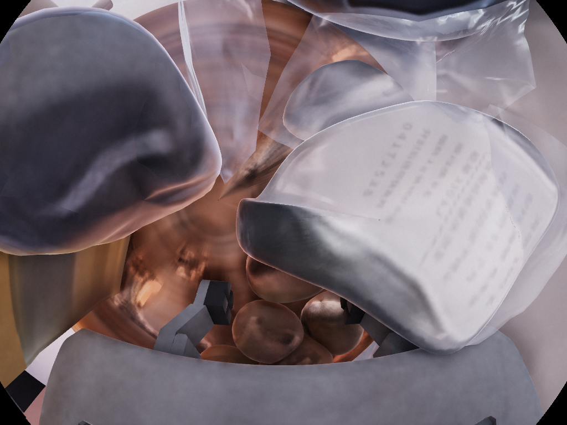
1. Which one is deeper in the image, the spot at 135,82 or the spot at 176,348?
spot at 176,348
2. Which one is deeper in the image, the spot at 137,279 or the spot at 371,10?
spot at 137,279
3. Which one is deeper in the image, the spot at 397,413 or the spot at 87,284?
spot at 87,284
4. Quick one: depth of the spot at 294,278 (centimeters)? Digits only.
10.8
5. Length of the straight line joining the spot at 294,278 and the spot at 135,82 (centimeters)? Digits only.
10.1
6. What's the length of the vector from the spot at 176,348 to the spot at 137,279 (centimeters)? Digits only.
8.1
